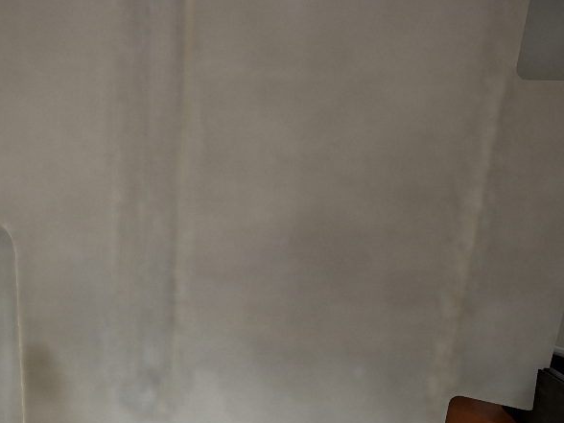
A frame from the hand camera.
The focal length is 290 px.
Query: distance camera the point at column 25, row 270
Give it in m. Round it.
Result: 0.06
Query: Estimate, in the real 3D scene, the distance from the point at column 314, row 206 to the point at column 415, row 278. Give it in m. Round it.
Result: 0.02
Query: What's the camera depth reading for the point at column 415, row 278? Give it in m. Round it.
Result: 0.05
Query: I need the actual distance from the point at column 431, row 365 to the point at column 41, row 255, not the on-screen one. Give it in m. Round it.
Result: 0.08
